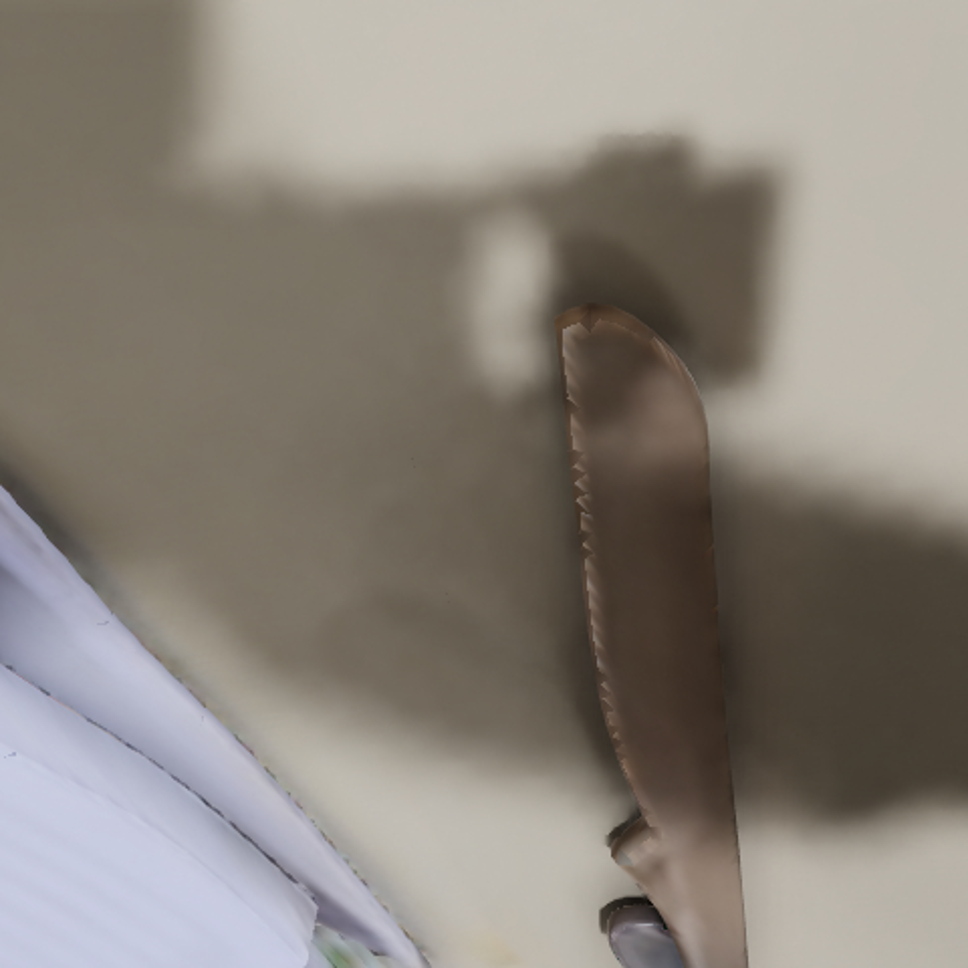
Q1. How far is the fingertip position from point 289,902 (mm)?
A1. 170

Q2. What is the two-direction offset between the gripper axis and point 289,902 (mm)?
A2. left 44, then down 146

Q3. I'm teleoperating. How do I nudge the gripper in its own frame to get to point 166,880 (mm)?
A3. left 63, then down 133, then forward 69

